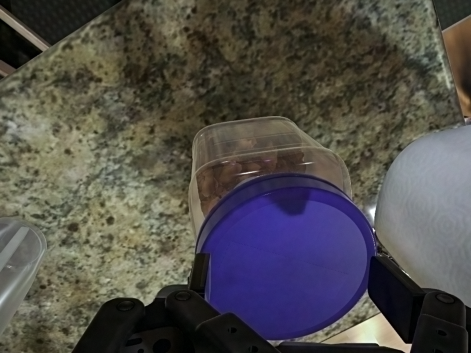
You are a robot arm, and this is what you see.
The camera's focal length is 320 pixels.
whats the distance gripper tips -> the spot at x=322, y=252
about 0.034 metres

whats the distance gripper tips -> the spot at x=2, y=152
about 0.308 metres

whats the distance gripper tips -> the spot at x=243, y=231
about 0.029 metres

